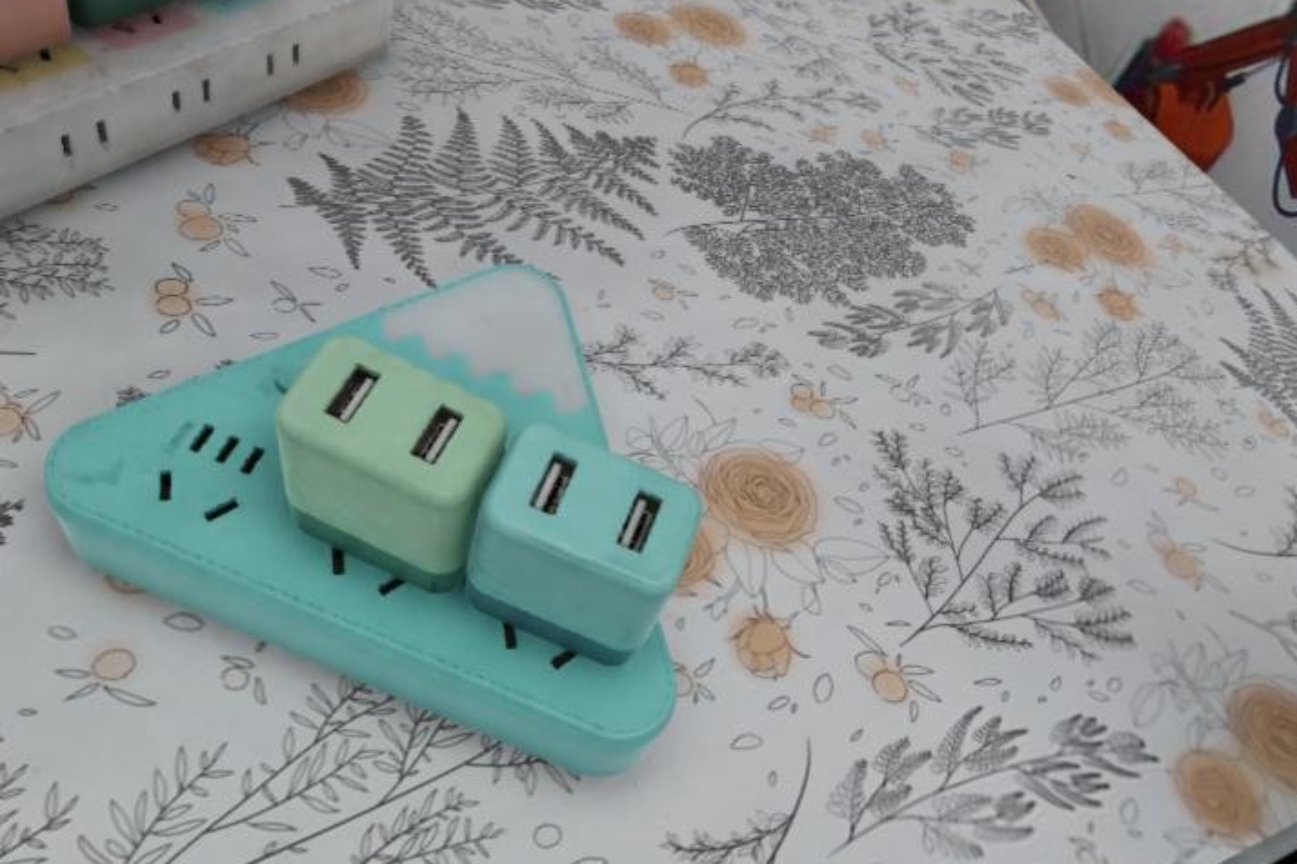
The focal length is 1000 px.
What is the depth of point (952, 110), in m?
0.52
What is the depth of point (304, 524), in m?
0.22
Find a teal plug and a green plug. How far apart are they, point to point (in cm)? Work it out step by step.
Teal plug: pixel (613, 550), depth ≈ 18.6 cm
Green plug: pixel (372, 444), depth ≈ 18.6 cm
Difference across the image ≈ 4.9 cm
Depth difference = 18.6 - 18.6 = 0.0 cm
Total distance = √(difference across the image² + depth difference²) = √(4.9² + 0.0²) = 4.9 cm
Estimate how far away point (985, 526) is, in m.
0.33
